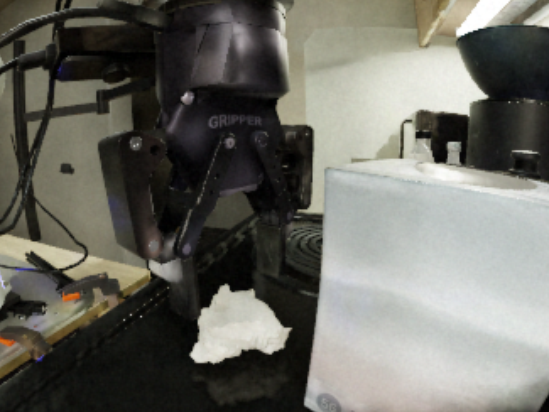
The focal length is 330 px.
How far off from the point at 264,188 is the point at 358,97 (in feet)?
4.12

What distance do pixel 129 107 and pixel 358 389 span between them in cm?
204.0

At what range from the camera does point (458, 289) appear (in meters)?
0.10

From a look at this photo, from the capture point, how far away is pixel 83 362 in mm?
179

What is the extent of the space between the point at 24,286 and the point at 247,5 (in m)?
0.58

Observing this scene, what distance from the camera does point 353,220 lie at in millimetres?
128

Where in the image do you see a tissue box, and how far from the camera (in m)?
(443,323), 0.106 m

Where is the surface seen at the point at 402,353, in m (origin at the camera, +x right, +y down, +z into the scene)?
(0.054, 0.057, 0.117)

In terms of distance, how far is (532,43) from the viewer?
39.5cm

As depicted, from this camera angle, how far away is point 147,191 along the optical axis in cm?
13.6

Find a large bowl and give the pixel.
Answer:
(497,48)

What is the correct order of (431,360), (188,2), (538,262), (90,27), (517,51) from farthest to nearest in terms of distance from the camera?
1. (517,51)
2. (90,27)
3. (188,2)
4. (431,360)
5. (538,262)

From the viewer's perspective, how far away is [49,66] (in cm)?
16.5

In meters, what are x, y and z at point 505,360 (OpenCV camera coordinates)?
(0.086, 0.051, 0.090)

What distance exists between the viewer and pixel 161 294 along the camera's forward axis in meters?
0.28

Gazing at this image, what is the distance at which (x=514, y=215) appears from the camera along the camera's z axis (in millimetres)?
87

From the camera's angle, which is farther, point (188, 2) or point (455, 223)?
point (188, 2)

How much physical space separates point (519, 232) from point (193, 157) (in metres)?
0.14

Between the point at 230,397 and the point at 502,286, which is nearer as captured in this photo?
the point at 502,286

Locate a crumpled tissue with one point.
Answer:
[255, 321]
